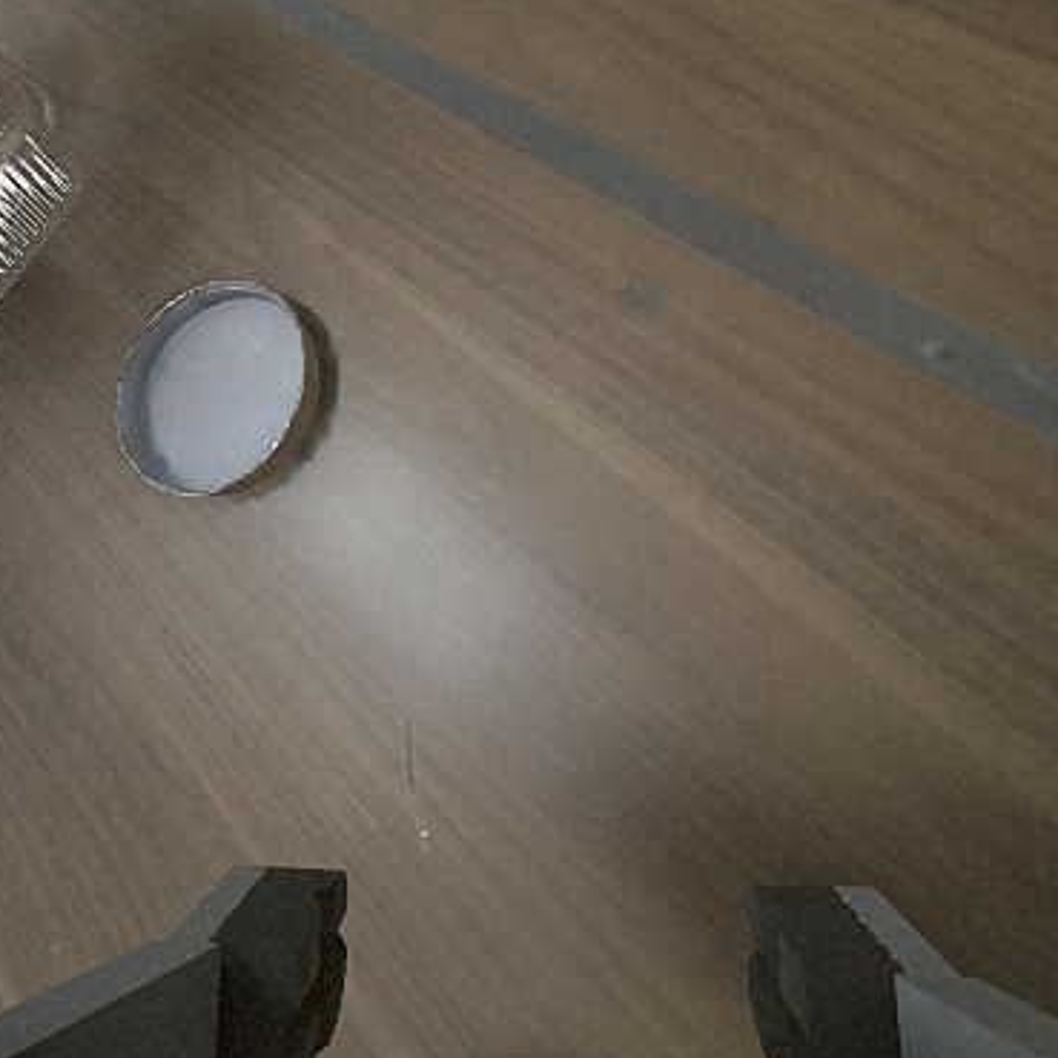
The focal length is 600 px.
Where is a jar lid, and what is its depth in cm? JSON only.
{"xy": [193, 391], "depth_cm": 24.2}
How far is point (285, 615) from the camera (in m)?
0.21
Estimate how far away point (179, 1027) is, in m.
0.06
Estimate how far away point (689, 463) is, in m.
0.18
